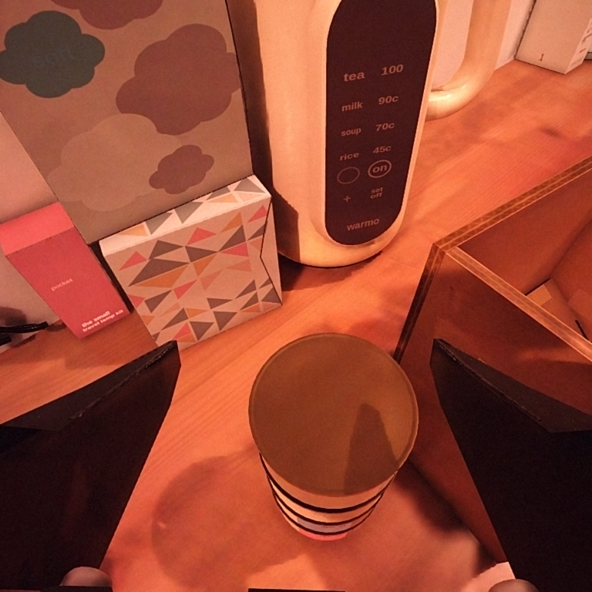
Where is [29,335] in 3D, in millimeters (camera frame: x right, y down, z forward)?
(-235, 35, 344)

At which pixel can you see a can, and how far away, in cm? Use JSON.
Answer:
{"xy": [317, 385], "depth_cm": 16.3}

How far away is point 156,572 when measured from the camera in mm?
233

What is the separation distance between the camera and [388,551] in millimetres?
235

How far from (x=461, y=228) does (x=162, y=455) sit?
0.244 meters

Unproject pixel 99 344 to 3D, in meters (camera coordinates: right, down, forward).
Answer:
(-0.168, 0.042, 0.334)

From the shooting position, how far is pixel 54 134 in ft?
0.616

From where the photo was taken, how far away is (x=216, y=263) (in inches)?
10.90

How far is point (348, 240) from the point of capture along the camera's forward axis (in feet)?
1.052

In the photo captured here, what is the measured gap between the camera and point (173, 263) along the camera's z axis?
258 mm

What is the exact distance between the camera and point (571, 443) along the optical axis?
0.239 feet

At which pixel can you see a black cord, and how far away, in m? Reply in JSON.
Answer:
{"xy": [9, 328], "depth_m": 0.307}

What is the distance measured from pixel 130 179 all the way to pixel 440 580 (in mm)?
292

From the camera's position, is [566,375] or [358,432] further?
[358,432]

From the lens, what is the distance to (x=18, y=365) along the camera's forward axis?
325 millimetres

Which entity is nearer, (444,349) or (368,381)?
(444,349)

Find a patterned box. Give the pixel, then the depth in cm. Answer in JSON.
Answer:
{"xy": [231, 267], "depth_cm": 28.7}

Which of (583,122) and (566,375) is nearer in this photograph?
(566,375)

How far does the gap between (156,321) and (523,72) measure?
684mm

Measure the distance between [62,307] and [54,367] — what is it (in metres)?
0.056
